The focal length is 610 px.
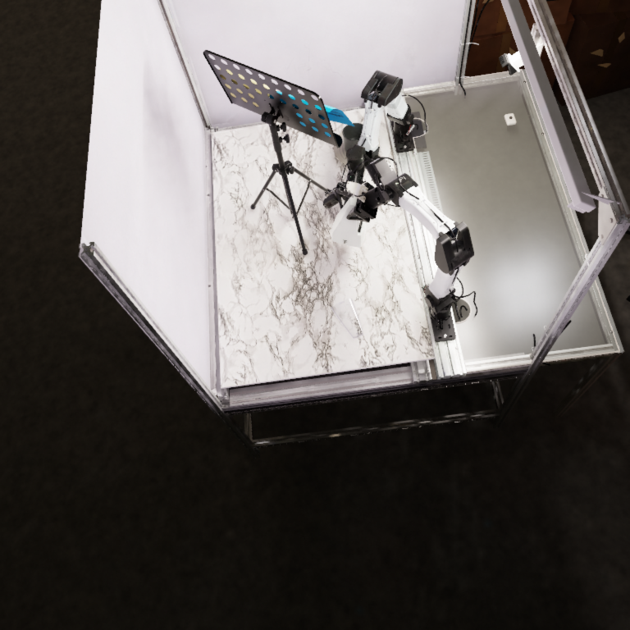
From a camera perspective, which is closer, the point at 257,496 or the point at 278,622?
the point at 278,622

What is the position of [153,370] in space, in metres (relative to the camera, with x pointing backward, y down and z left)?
(-2.884, 0.263, 0.766)

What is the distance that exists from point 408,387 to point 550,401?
93.3 centimetres

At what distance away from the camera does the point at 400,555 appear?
2.42m

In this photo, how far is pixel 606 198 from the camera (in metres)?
1.24

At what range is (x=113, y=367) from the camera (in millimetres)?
2913

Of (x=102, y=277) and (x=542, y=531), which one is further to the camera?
(x=542, y=531)

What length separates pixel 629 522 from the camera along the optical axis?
2.39 metres

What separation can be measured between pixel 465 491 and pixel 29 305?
2.31 meters

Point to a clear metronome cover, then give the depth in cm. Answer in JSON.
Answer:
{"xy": [343, 314], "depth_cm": 204.3}

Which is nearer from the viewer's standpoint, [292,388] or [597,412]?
[292,388]

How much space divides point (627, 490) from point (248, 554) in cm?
155.3

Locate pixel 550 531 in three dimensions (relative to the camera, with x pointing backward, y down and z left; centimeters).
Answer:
(-240.2, 85.6, -93.0)

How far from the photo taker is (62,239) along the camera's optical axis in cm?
327.7

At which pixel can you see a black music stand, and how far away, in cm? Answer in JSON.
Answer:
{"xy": [283, 115], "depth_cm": 181.7}

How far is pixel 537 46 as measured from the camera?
1554 mm

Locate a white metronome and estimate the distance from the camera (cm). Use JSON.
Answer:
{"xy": [345, 236], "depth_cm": 201.5}

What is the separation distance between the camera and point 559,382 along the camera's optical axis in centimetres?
265.5

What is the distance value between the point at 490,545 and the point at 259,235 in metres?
1.51

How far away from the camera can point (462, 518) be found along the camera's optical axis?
245.7cm
